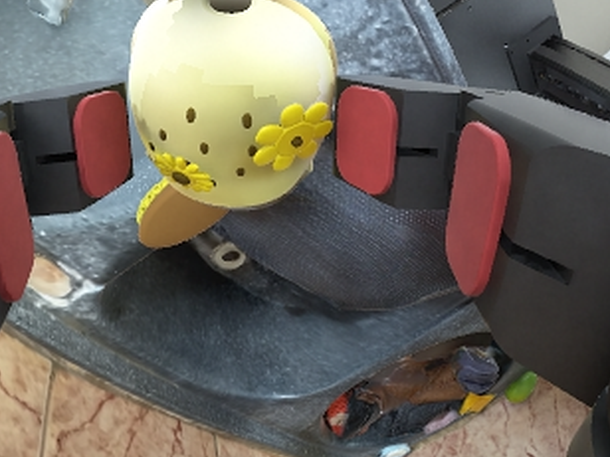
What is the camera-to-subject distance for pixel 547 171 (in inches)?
2.34

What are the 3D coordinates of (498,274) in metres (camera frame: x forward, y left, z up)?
(0.074, -0.037, -0.009)

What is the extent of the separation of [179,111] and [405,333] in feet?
2.099

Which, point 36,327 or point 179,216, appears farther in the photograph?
point 36,327

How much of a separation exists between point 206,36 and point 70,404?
49.9 cm

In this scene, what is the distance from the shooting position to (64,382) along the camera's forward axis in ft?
1.459

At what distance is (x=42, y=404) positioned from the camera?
1.292ft

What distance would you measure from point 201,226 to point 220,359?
378 mm

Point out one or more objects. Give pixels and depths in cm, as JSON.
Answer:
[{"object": "brown cloth", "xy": [424, 380], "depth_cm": 94.9}, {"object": "yellow clog", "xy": [206, 64], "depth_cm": 11.3}, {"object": "purple grey garment", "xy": [474, 374], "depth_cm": 90.0}]

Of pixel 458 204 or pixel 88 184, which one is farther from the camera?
pixel 88 184

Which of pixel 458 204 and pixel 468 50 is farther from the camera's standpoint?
pixel 468 50

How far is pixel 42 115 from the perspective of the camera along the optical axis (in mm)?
104

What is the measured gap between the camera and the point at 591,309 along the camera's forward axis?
0.057 meters

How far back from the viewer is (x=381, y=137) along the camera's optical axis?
12.7 centimetres

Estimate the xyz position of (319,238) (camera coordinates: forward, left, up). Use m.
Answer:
(0.565, -0.020, -0.013)

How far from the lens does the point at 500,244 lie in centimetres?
7.4

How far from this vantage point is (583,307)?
0.058 m

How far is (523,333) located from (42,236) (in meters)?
0.460
